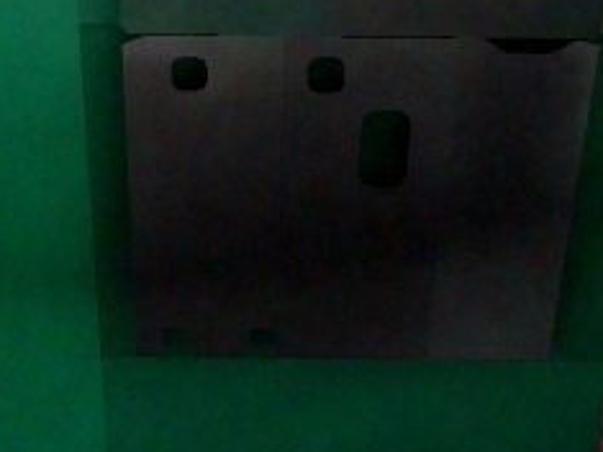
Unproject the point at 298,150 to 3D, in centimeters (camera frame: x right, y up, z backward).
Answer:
(0.0, 1.2, -18.6)

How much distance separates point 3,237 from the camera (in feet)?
0.65

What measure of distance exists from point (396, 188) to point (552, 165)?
0.081 feet

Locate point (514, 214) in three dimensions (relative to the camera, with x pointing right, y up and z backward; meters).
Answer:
(0.034, 0.002, -0.194)

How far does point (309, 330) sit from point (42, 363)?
0.05 metres

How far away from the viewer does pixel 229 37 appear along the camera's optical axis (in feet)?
0.58

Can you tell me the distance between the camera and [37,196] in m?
0.19

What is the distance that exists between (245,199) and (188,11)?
33 mm

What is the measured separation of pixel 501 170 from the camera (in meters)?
0.19

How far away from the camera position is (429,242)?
7.72 inches

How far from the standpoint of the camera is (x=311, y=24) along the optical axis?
175 millimetres

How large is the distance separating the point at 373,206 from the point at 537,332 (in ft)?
0.12

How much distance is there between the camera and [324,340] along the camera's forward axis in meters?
0.21

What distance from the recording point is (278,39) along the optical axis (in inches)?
6.95

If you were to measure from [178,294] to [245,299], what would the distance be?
1.1cm

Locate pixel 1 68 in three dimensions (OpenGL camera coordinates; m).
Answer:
(-0.046, 0.024, -0.182)

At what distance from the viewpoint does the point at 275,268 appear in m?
0.20
